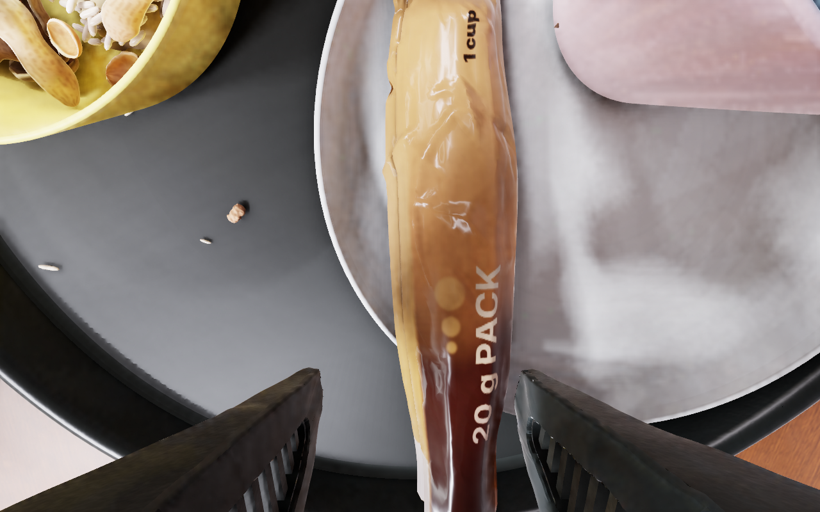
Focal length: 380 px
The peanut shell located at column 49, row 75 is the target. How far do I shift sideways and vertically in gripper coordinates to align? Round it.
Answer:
The in-plane displacement from the gripper axis to the peanut shell located at column 49, row 75 amounts to 10 cm to the left and 8 cm up.
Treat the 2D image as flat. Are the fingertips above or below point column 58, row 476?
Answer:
The fingertips appear above point column 58, row 476 in the 2D image.
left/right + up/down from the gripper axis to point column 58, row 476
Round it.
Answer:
Just 17 cm to the left and 9 cm down.
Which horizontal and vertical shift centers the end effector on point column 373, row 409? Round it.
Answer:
Needs 2 cm to the left and 5 cm down to point at point column 373, row 409.
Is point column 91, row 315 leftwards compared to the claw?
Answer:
yes
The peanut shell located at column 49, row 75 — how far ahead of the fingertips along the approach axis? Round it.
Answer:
The peanut shell located at column 49, row 75 is 4 cm ahead.
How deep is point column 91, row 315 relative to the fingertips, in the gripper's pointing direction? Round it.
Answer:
Point column 91, row 315: 5 cm.
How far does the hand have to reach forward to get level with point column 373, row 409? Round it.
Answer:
5 cm from the fingertips.
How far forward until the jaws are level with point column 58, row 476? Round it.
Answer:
6 cm.
